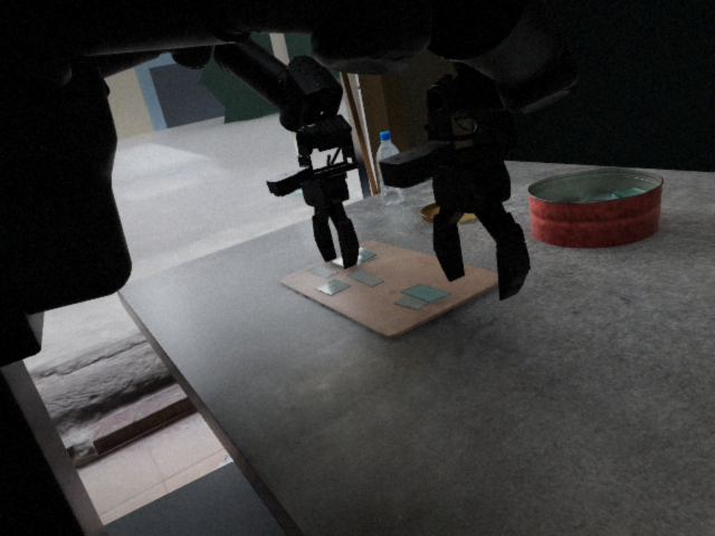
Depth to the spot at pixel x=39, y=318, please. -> It's 0.675 metres away.
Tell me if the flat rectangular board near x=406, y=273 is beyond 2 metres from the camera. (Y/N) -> N.
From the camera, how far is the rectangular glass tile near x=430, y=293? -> Around 0.824 metres.
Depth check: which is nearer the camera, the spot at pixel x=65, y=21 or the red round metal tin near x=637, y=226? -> The spot at pixel x=65, y=21, it seems.
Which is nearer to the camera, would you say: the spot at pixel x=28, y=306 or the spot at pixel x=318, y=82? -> The spot at pixel x=28, y=306 is closer.
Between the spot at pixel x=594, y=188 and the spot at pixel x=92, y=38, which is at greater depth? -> That's the spot at pixel x=594, y=188.
